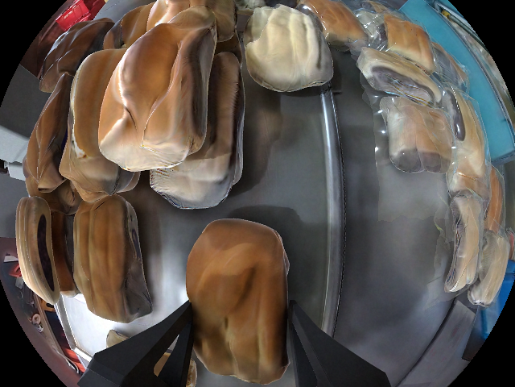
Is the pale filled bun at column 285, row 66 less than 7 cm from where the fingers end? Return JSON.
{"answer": false}
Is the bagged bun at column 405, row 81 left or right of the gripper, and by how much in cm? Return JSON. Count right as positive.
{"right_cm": 14.5}
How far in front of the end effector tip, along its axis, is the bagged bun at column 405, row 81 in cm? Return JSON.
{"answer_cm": 5.6}
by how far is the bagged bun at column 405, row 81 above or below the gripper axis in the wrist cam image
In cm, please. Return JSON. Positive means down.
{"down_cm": -16.6}
